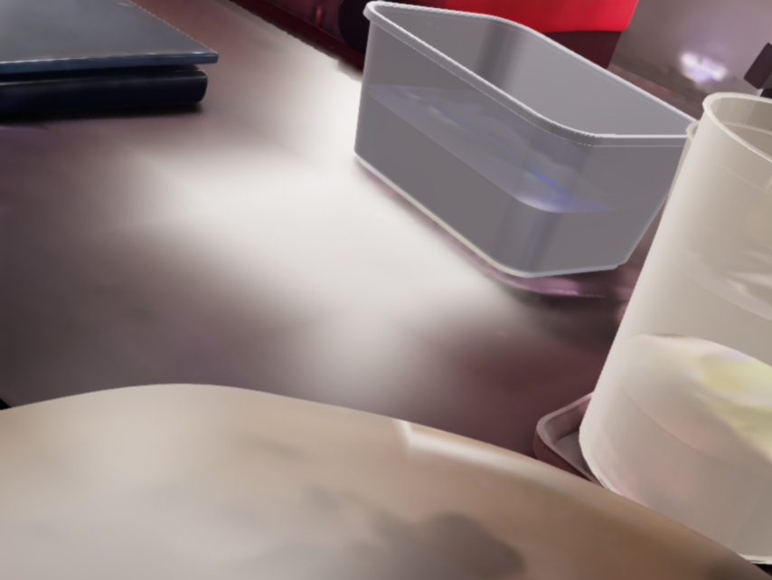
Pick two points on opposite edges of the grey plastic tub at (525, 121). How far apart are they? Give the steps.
True span ≈ 15.3 cm
Opposite edges: (364, 62), (651, 221)
Apparent span = sqrt((651 - 364)^2 + (221 - 62)^2) = 328 px
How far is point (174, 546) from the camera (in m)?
0.232
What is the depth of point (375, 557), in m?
0.249
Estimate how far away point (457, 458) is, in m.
0.293
